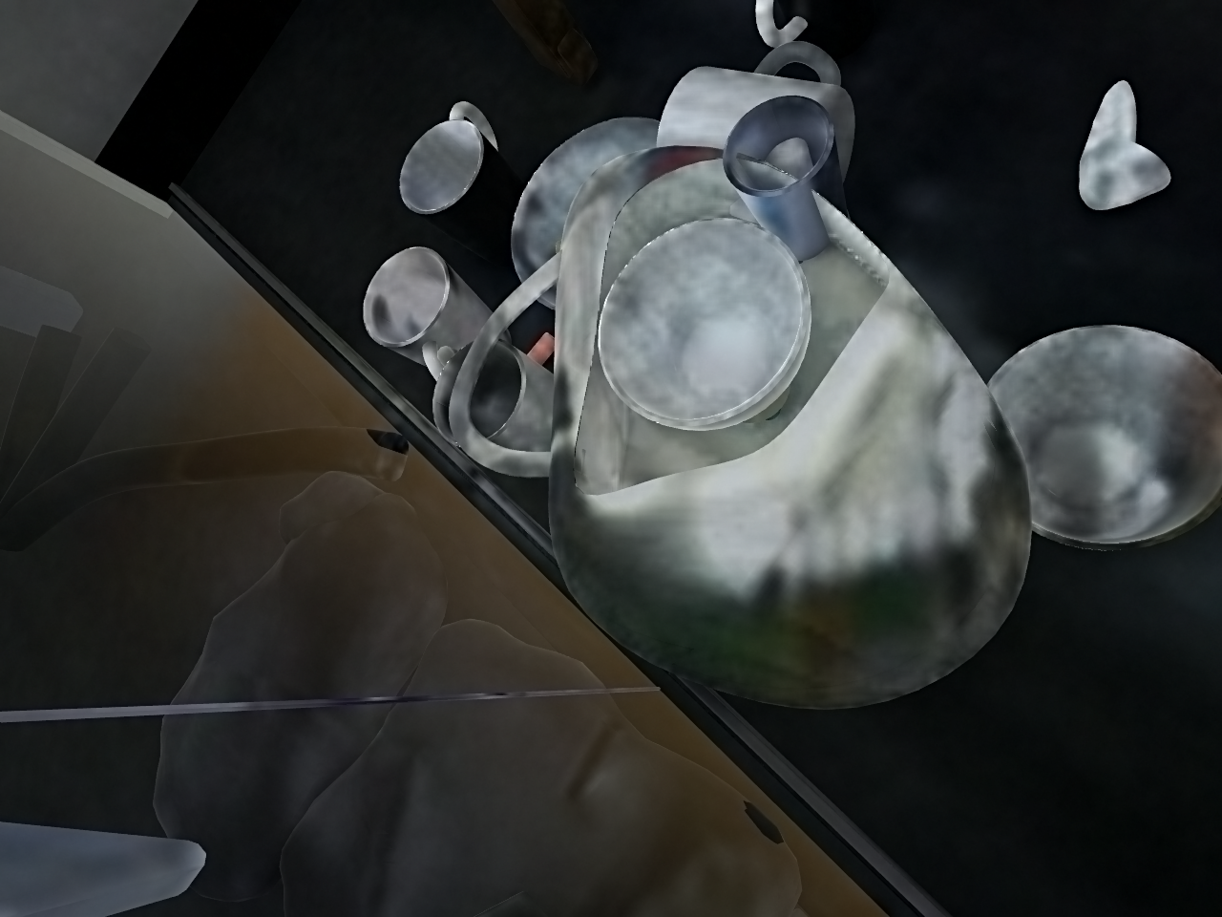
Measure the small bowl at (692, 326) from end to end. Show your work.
Real span ≈ 12.2 cm
Opposite edges: (599, 324), (810, 324)
Span in the image = 810 − 599 = 211 px
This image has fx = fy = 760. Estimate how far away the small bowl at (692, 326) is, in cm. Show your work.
Distance from the camera = focal length × real span / span in the image = 760 × 12.2 / 211 = 43.9 cm
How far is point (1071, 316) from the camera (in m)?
0.541
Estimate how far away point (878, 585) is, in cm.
37.2
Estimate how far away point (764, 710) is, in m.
0.571
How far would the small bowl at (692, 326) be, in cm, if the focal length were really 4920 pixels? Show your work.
Distance from the camera = focal length × real span / span in the image = 4920 × 12.2 / 211 = 284.5 cm
